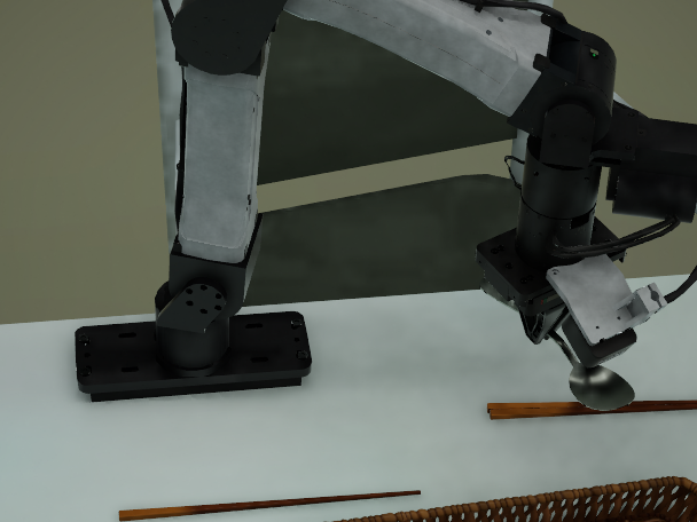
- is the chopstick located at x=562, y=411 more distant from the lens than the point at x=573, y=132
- yes
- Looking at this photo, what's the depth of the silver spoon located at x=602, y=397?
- 1.36 metres
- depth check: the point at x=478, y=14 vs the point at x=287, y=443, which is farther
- the point at x=287, y=443
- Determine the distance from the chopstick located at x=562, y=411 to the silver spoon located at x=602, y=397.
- 0.12 metres
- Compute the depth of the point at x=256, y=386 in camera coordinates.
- 1.49 metres
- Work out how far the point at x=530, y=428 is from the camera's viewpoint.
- 1.47 metres
